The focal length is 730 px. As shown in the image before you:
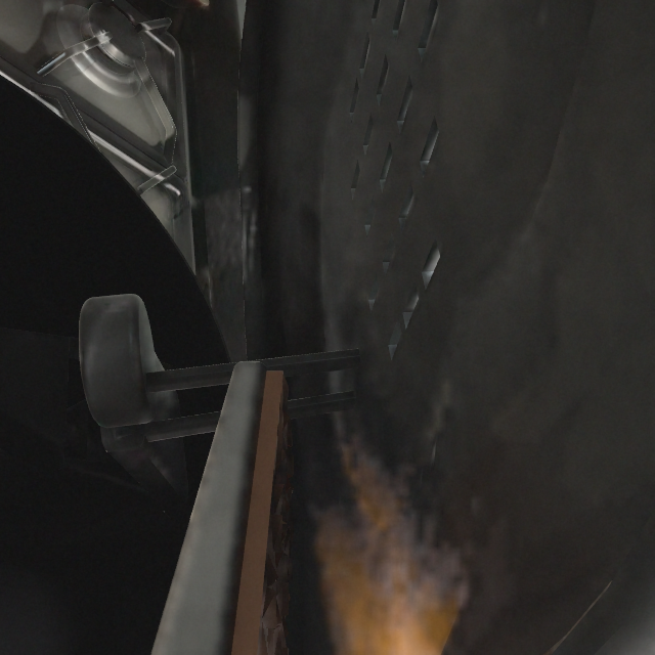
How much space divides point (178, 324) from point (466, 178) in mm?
165

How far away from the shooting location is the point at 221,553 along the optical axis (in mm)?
63

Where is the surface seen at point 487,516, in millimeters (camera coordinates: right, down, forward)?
(14, 17, 66)

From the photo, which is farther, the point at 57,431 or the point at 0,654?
the point at 0,654

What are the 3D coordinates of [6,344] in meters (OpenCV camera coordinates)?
(-0.076, 0.004, 0.172)

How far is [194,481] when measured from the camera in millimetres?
206

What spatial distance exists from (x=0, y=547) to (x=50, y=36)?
0.63 metres

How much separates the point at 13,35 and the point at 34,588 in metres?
0.60

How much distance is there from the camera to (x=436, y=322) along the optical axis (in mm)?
97

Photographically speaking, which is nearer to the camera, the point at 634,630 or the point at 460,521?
the point at 634,630

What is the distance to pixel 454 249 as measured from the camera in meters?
0.09

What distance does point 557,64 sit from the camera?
63 mm

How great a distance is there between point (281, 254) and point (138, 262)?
0.163 feet

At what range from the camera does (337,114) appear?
162mm

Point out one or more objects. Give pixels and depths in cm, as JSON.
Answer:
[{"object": "stove grate", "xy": [159, 33], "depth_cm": 87.8}, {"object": "burner cap", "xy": [128, 46], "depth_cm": 77.2}]

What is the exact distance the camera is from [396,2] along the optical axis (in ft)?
0.37

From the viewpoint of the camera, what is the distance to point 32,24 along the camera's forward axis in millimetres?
707

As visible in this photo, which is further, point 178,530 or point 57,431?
point 178,530
